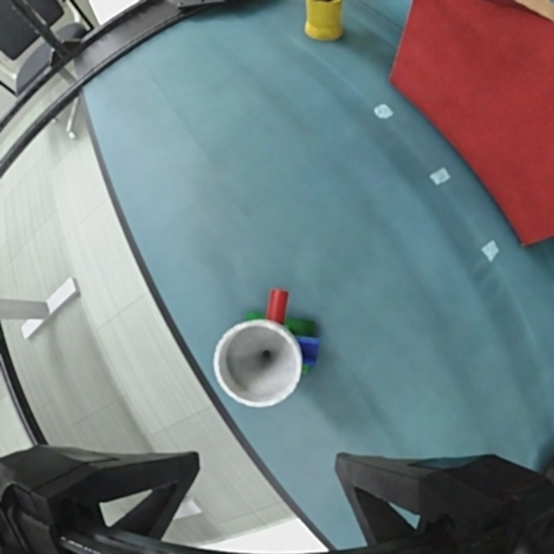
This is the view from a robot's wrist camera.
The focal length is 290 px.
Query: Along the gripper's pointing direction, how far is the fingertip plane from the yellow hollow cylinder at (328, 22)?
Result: about 87 millimeters
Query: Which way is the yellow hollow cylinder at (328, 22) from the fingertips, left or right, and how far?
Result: right by 69 millimeters
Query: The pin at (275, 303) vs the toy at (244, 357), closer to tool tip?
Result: the toy
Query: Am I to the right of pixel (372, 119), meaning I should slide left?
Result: no
